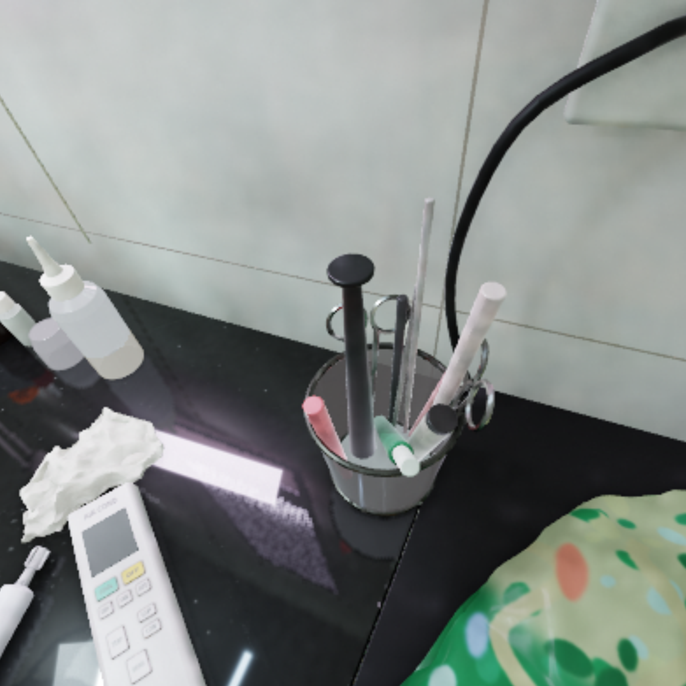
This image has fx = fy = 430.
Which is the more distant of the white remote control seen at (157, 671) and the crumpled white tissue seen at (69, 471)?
the crumpled white tissue
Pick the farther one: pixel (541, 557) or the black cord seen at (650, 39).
pixel (541, 557)
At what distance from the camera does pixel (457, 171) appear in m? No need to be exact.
roughly 0.27 meters
